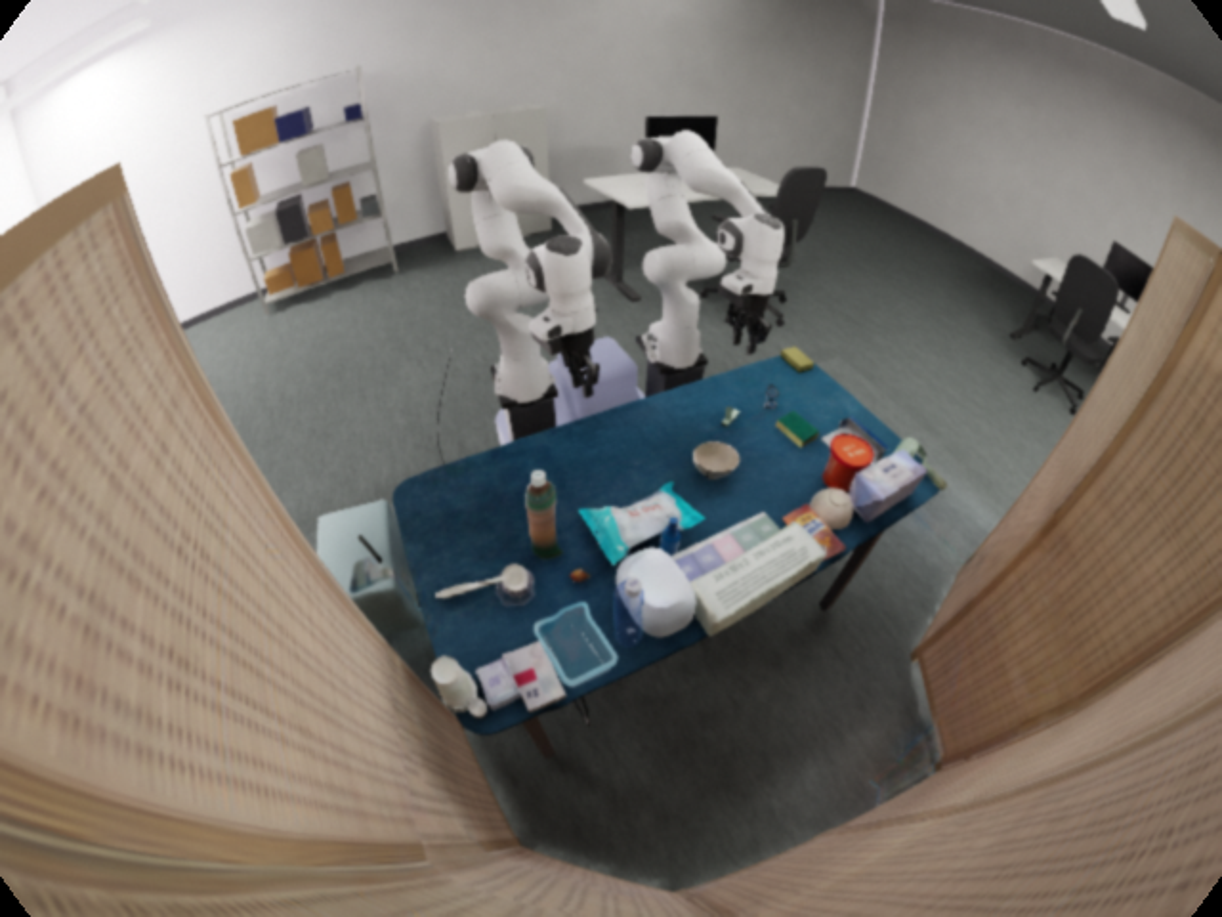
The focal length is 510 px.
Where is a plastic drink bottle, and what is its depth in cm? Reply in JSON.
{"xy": [541, 545], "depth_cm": 106.8}
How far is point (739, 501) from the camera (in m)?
1.23
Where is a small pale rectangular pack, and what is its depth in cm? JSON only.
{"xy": [497, 688], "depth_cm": 86.5}
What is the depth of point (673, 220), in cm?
132.4
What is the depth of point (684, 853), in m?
1.22
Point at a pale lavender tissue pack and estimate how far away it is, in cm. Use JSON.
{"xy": [884, 486], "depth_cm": 112.4}
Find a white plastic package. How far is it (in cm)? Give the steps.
Pixel: (644, 516)
Endpoints: (595, 538), (680, 496)
Span in the image = sqrt((680 - 595)^2 + (538 - 496)^2) = 95 px
Real span: about 22.5 cm
Depth = focal length * real span / span in the image = 510 * 22.5 / 95 = 120.8 cm
